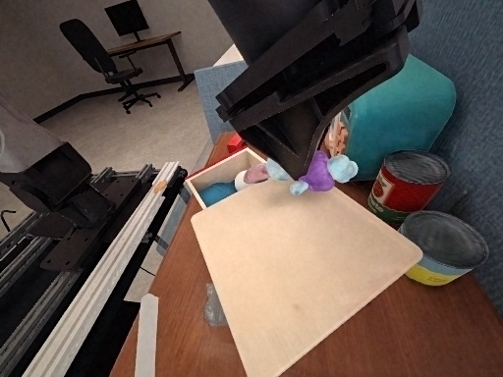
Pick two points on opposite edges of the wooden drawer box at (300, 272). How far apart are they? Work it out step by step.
True span ≈ 14.4 cm
Endpoints: (235, 192), (342, 323)
Span in pixels = √((342 − 235)² + (323 − 192)²) = 169 px
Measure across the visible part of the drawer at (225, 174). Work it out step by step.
True span ≈ 11.1 cm
Endpoints: (193, 194), (258, 155)
Span in pixels = √((258 − 193)² + (194 − 155)²) = 76 px
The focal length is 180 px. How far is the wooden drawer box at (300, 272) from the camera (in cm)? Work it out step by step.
Distance = focal length × true span ÷ span in pixels = 180 × 14.4 ÷ 169 = 15.3 cm
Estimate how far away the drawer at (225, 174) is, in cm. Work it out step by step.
Distance = focal length × true span ÷ span in pixels = 180 × 11.1 ÷ 76 = 26.3 cm
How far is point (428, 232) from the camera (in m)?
0.19
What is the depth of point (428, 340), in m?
0.17
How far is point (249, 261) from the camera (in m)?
0.16
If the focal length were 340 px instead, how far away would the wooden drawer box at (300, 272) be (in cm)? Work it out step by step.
Distance = focal length × true span ÷ span in pixels = 340 × 14.4 ÷ 169 = 29.0 cm
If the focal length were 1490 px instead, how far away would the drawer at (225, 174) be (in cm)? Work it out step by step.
Distance = focal length × true span ÷ span in pixels = 1490 × 11.1 ÷ 76 = 217.6 cm
